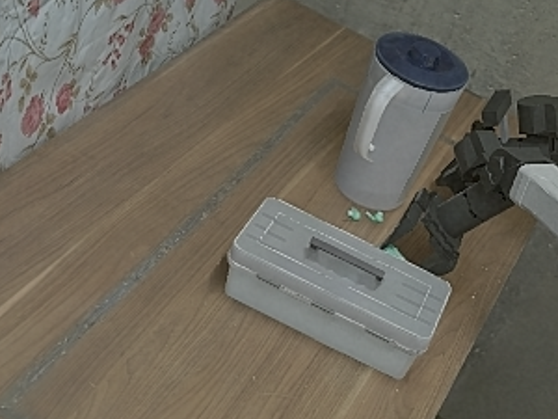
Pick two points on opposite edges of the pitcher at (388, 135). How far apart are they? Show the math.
Actual size: about 14.3 cm
Opposite edges: (349, 122), (431, 151)
Size in the image = sqrt((431 - 349)^2 + (151 - 122)^2) = 87 px
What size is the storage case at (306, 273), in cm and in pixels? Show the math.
Actual size: about 30.7 cm
Opposite edges: (235, 238), (433, 336)
Size in the image = sqrt((433 - 235)^2 + (336 - 238)^2) = 221 px
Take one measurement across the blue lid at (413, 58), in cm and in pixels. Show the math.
Actual size: about 15.4 cm
Opposite edges: (377, 40), (464, 84)
Size in the image = sqrt((464 - 377)^2 + (84 - 40)^2) = 97 px
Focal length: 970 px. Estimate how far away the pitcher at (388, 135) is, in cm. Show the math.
Distance from the camera = focal length * actual size / size in the image = 970 * 14.3 / 87 = 159.4 cm
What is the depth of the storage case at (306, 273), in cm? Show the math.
Distance from the camera = focal length * actual size / size in the image = 970 * 30.7 / 221 = 134.7 cm
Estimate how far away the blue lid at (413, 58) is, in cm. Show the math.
Distance from the camera = focal length * actual size / size in the image = 970 * 15.4 / 97 = 154.0 cm
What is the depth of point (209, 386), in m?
1.280
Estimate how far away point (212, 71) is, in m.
1.829
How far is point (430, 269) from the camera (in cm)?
146.0
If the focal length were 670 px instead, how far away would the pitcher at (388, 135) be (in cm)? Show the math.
Distance from the camera = focal length * actual size / size in the image = 670 * 14.3 / 87 = 110.1 cm
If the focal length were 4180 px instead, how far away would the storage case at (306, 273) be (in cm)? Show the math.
Distance from the camera = focal length * actual size / size in the image = 4180 * 30.7 / 221 = 580.7 cm
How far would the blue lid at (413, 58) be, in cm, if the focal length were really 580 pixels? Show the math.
Distance from the camera = focal length * actual size / size in the image = 580 * 15.4 / 97 = 92.1 cm
